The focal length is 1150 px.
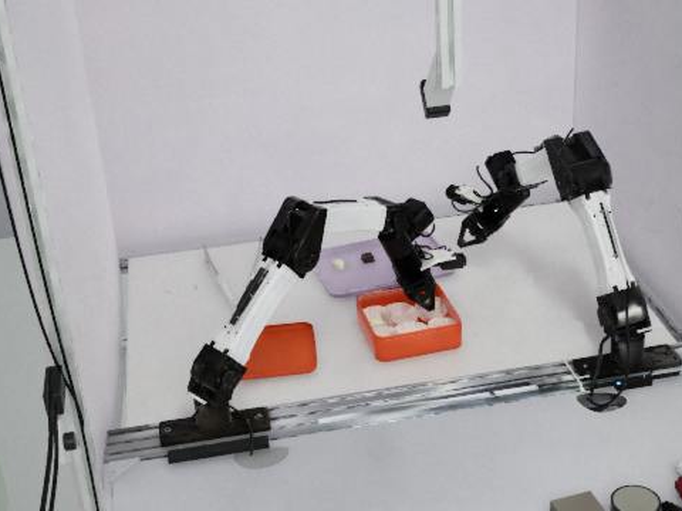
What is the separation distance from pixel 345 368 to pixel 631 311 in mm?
569

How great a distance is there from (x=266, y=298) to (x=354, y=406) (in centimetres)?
27.4

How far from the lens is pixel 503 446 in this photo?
2046 millimetres

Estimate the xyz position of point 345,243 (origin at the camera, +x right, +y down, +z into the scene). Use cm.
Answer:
(1.2, -2.9, 278.2)

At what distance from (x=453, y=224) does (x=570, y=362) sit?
677 mm

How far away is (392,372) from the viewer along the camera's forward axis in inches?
89.58

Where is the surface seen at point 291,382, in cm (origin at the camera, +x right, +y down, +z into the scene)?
(-9.7, 25.1, 226.9)

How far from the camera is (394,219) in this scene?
2257mm

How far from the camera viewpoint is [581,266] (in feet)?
8.544

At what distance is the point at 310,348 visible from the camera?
2.373m

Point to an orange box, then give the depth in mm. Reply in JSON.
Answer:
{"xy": [378, 348], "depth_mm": 2297}

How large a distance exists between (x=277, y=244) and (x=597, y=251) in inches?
23.99

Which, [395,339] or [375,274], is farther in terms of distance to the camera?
[375,274]

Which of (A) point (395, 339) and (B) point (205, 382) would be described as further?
(A) point (395, 339)

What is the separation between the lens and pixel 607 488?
6.317 ft

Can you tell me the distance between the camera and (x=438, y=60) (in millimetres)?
1581

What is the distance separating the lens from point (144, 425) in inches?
84.69

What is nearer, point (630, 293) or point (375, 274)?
point (630, 293)
